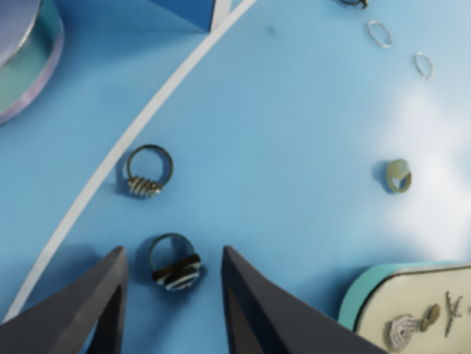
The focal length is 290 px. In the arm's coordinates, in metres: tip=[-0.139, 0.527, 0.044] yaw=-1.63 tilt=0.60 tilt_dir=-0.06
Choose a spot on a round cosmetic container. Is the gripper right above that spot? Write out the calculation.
Round cosmetic container: pixel (1, 15)
Where the gripper would land: (174, 255)
Error right in the picture ~ -0.065 m
Error up in the picture ~ 0.088 m
Picture right, in the arm's axes = (cos(yaw), sin(yaw)) = (cos(-1.63), sin(-1.63)) = (-0.059, -0.998)
Picture up, in the arm's axes = (-sin(yaw), cos(yaw)) = (0.998, -0.059)
Move = error right * picture right + error up * picture up = -0.065 * (-0.059, -0.998) + 0.088 * (0.998, -0.059) = (0.092, 0.060) m
New position = tip + move = (-0.139, 0.527) + (0.092, 0.060) = (-0.047, 0.587) m
Length of the move = sqrt(0.092**2 + 0.060**2) = 0.110 m
Lined up (within 0.02 m)? 0.110 >= 0.02, so no
